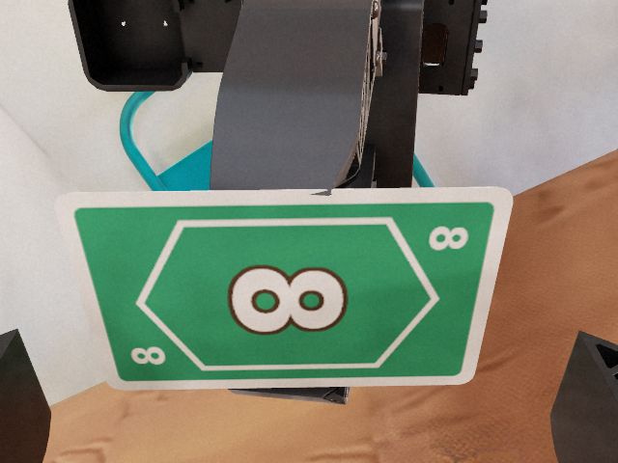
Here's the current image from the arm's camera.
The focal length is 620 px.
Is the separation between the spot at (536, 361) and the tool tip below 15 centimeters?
nope

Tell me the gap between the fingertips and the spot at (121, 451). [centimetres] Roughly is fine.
44 centimeters

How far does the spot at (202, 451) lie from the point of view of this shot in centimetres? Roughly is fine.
46 centimeters

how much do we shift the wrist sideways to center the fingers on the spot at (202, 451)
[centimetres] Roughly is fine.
left: 8 centimeters

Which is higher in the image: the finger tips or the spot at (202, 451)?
the finger tips

